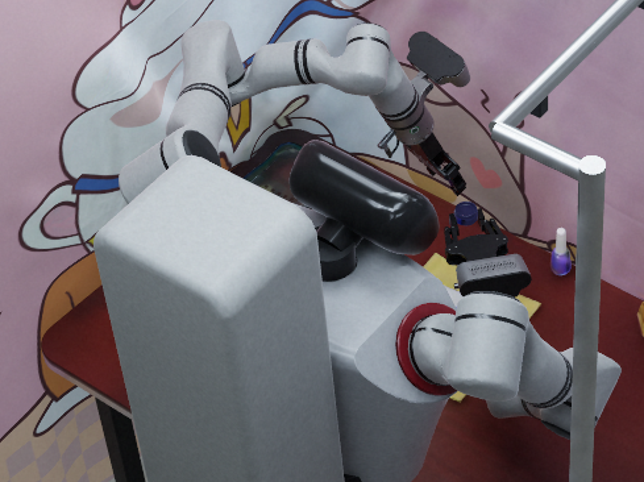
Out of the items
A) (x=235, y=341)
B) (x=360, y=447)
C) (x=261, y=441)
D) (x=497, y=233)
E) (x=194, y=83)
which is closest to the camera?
(x=235, y=341)

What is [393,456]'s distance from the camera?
2.40 meters

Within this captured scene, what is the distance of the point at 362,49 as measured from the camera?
254.9 cm

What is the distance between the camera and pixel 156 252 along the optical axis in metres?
2.06

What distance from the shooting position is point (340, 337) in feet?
7.46

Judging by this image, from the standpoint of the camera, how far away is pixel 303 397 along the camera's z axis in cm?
222.5

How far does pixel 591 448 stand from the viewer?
1.89m

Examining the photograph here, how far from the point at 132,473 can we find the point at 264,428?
106.3cm

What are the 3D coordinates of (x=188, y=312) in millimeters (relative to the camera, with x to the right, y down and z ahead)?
(-137, 74, 2061)

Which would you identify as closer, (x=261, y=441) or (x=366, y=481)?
(x=261, y=441)

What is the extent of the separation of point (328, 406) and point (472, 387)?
192 millimetres

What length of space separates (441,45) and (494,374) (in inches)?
26.19

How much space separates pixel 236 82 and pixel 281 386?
1.947 feet

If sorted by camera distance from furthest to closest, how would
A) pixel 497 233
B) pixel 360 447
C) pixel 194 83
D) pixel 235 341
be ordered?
pixel 497 233 → pixel 194 83 → pixel 360 447 → pixel 235 341

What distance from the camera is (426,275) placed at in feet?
7.65

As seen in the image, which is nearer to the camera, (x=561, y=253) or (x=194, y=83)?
(x=194, y=83)

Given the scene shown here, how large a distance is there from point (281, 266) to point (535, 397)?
405mm

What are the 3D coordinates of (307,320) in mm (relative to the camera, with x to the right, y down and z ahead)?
(-16, 86, 2157)

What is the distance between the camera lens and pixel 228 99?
100.84 inches

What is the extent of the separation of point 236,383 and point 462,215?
0.82m

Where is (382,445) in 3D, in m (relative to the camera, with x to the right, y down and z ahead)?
(0.072, 0.244, 2.374)

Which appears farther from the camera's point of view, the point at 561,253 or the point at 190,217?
the point at 561,253

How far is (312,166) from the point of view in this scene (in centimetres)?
232.6
